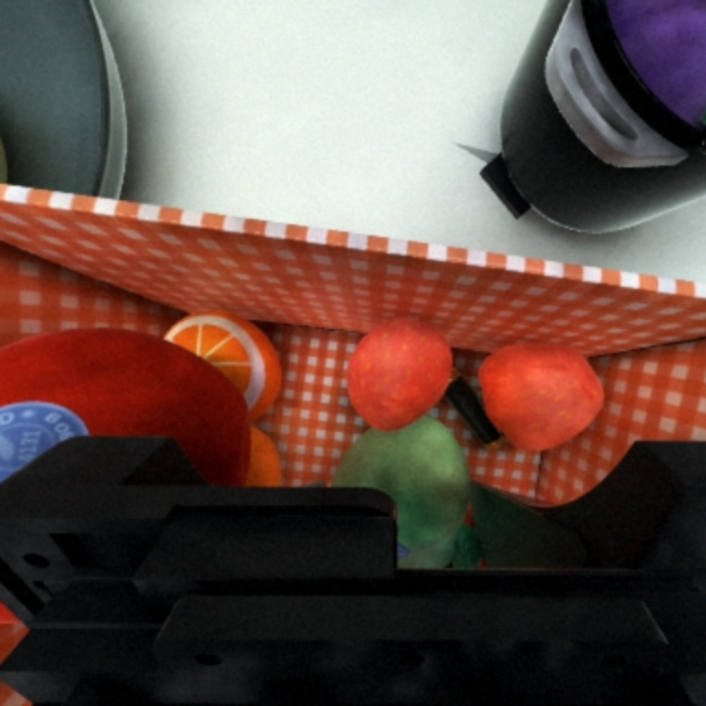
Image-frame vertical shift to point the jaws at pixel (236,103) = up
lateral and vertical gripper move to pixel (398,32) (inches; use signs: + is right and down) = 0.0, -8.5
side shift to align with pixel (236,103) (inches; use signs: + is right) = -3.6
